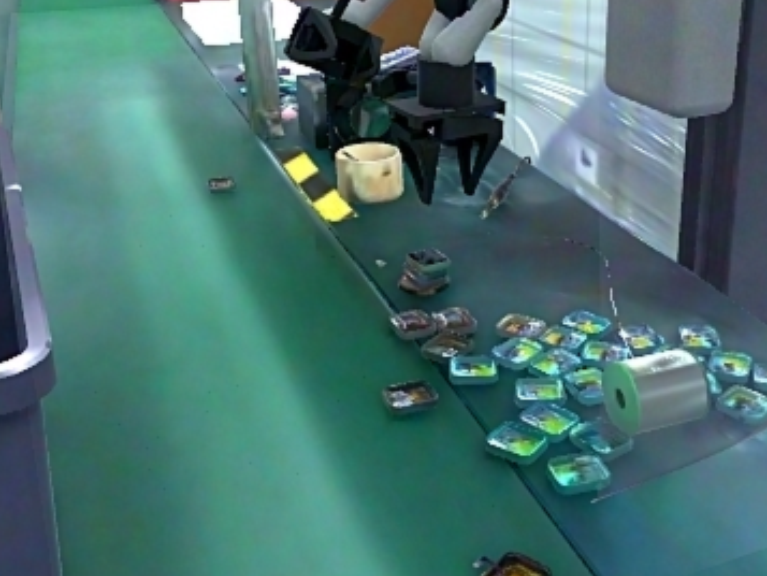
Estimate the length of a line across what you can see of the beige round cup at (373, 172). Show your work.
Physical span ≈ 8.4 cm
Edges: (337, 175), (401, 171)
Span in the image = √((401 − 337)² + (175 − 171)²) = 64 px
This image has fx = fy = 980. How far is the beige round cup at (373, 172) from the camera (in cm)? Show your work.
Distance from the camera = focal length × physical span ÷ span in the image = 980 × 8.4 ÷ 64 = 128.6 cm
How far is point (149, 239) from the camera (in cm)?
119.7
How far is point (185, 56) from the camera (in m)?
2.17
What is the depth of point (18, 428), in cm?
45.3
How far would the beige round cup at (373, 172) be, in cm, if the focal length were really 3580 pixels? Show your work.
Distance from the camera = focal length × physical span ÷ span in the image = 3580 × 8.4 ÷ 64 = 469.9 cm
